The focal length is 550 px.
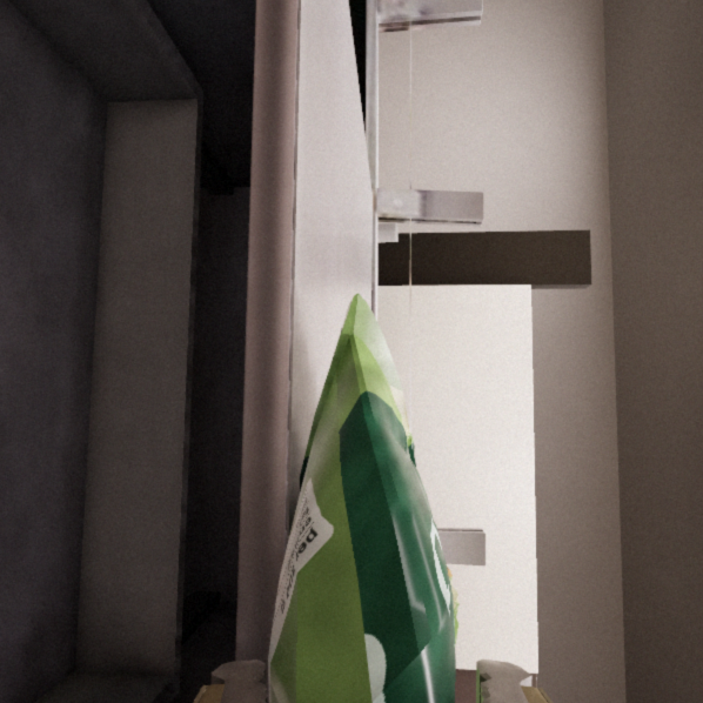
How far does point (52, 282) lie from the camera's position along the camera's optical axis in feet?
1.391

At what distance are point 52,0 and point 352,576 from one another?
17.09 inches

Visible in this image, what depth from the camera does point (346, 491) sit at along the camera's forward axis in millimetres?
156

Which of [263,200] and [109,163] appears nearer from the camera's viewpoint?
[263,200]

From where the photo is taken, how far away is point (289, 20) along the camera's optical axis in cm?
23.0

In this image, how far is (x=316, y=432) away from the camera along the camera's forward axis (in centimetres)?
21.3

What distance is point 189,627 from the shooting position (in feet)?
1.973

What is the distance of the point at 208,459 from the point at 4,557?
1.216 feet

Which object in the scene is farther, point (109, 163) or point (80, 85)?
point (109, 163)

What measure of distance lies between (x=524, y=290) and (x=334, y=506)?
109.1cm

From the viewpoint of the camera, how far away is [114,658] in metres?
0.451

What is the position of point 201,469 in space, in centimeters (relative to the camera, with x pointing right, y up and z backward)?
(-20.3, -16.0, -73.8)

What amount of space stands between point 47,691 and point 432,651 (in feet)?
1.402

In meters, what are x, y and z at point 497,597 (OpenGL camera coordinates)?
(0.296, -0.497, -1.107)

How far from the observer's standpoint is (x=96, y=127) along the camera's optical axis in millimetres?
487

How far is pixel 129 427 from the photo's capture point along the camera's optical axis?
47.1 cm

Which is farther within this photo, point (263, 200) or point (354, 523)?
point (263, 200)
